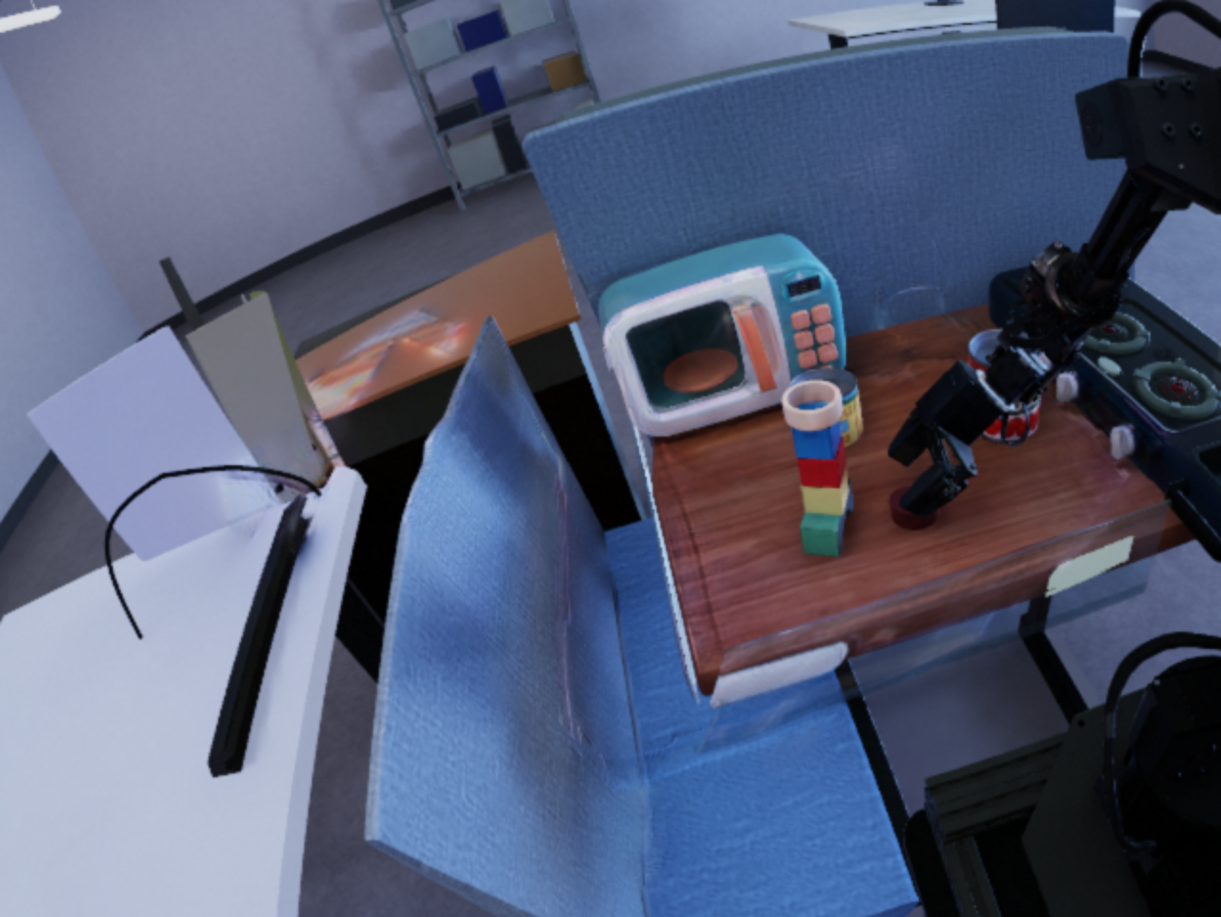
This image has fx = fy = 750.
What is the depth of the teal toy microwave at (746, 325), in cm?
71.0
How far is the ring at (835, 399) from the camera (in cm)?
53.0
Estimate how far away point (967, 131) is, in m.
0.655
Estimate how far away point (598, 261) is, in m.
0.711
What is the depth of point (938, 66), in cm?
60.4
